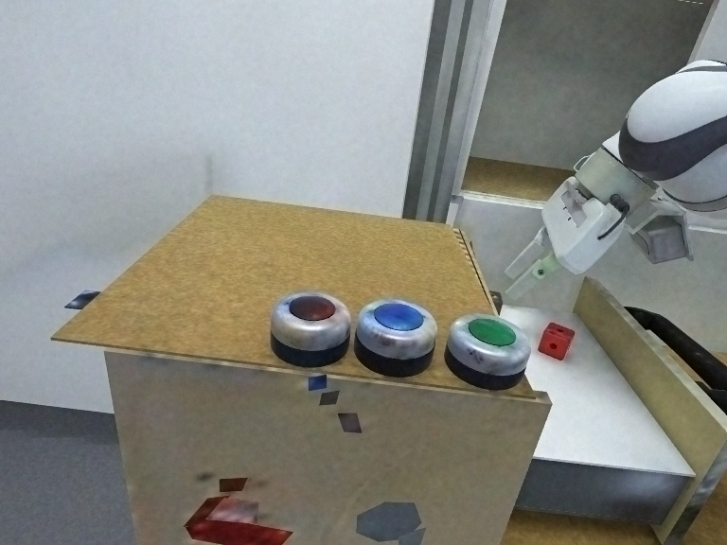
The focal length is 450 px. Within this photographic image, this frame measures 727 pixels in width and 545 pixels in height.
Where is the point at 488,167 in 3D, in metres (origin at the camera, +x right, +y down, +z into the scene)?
(0.274, -0.228, 0.992)

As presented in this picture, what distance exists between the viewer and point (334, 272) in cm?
55.2

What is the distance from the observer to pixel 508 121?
1046 millimetres

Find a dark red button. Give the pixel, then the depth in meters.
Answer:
[298, 308], 0.389 meters

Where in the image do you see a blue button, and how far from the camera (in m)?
(399, 323), 0.385 m

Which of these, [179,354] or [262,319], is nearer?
[179,354]

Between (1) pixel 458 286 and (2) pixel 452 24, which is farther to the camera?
(2) pixel 452 24

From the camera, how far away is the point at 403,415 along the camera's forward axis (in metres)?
0.393

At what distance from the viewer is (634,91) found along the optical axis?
1.004 metres

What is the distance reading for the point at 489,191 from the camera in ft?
2.660

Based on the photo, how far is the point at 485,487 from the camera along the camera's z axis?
1.399ft

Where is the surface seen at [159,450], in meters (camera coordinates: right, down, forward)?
(-0.191, 0.167, 0.426)

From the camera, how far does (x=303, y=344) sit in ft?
1.219

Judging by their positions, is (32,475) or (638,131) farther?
(32,475)

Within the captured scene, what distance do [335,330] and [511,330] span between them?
0.512 ft

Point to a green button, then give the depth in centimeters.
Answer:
(490,331), 39.3 centimeters

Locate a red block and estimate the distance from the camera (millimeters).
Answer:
(561,338), 605 millimeters

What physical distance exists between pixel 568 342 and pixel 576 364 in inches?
1.52

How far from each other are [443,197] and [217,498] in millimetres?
537

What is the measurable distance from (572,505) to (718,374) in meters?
0.239

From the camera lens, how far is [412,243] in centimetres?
66.4
